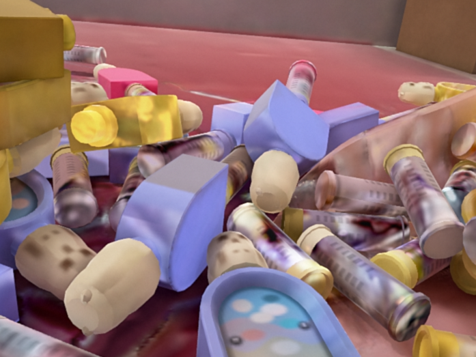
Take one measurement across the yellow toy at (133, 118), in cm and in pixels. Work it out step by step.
True size ≈ 2.6 cm
Edges: (131, 96), (137, 146)
Apparent size = √((137 − 131)² + (146 − 96)²) = 50 px
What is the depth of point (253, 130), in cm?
29.1
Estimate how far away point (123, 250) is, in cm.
17.6
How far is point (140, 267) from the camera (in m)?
0.175
